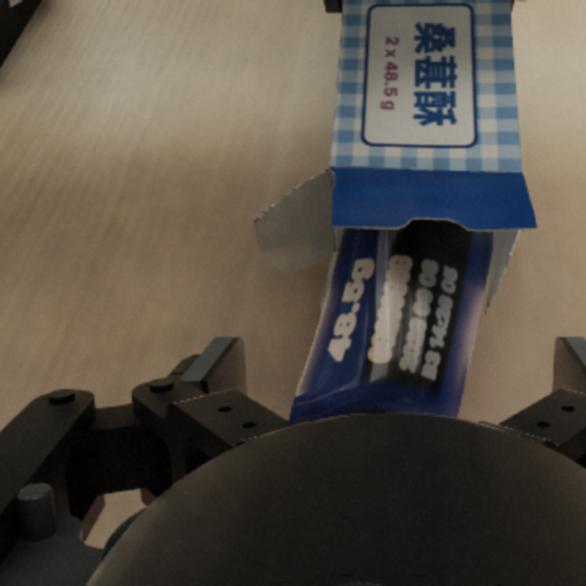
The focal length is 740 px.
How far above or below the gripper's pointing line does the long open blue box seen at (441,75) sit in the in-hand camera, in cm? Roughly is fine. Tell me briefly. 8 cm up in the wrist view.
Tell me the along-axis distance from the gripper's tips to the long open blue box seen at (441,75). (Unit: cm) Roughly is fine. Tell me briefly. Still 3 cm.
